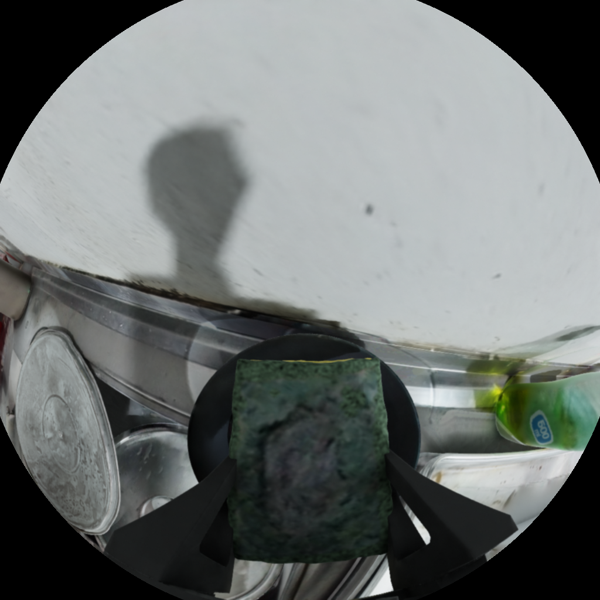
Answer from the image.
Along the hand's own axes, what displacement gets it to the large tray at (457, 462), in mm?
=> right by 123 millimetres, down by 60 millimetres, forward by 9 millimetres
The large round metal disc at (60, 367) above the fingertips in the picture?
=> yes
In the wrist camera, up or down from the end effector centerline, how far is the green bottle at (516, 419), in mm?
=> down by 47 millimetres
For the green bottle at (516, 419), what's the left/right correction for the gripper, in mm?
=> right by 208 millimetres
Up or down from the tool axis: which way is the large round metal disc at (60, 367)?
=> down
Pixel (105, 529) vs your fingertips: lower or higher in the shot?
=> lower
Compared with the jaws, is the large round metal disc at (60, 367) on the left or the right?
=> left
